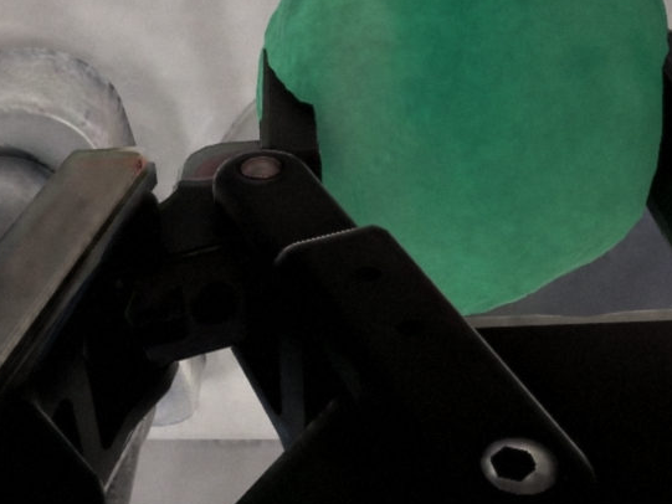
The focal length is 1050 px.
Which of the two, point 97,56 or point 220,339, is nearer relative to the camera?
point 220,339

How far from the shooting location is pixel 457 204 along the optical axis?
5.74 inches

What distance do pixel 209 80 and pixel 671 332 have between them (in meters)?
0.174

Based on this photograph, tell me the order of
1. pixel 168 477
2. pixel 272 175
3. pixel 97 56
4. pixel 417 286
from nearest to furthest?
pixel 417 286, pixel 272 175, pixel 97 56, pixel 168 477

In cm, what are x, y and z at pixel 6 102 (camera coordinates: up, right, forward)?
(3.5, -7.7, 24.1)

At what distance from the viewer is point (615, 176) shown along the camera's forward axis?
0.149 meters

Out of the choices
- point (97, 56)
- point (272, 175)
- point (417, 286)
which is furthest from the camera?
point (97, 56)

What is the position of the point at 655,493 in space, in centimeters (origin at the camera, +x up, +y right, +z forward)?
(-2.0, 2.6, 8.5)

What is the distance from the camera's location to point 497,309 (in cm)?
36.8

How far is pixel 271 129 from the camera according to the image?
14.0 cm

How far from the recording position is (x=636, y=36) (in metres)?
0.147

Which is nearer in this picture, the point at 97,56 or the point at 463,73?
the point at 463,73

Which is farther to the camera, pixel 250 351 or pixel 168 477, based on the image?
pixel 168 477

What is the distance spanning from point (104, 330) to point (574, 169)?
0.067 m

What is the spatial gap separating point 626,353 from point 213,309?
50mm

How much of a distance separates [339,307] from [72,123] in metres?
0.165

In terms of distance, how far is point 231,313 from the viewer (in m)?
0.127

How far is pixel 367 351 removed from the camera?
0.091m

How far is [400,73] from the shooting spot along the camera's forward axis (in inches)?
5.50

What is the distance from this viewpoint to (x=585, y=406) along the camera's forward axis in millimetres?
94

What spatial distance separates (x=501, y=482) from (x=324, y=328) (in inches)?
1.00

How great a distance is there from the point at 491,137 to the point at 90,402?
64 millimetres

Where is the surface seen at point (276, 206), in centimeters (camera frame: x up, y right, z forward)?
(0.5, -0.7, 11.8)
